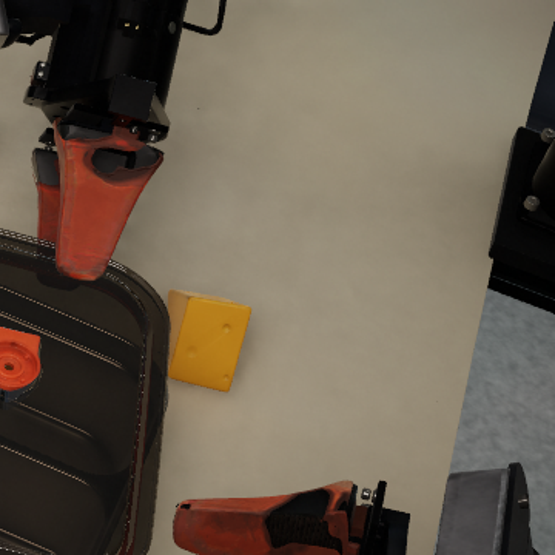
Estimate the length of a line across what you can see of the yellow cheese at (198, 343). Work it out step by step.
True span ≈ 5.0 cm
Opposite edges: (189, 383), (211, 296)
Apparent span = √((211 - 189)² + (383 - 296)²) = 90 px
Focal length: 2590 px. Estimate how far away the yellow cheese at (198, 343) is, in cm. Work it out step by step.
Distance from the camera = focal length · true span / apparent span = 2590 · 5.0 / 90 = 143.9 cm
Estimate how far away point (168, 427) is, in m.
1.361
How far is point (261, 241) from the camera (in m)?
1.493
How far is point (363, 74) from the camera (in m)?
1.641
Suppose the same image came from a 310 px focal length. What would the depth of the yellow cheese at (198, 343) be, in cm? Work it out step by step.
Distance from the camera = focal length · true span / apparent span = 310 · 5.0 / 90 = 17.2 cm
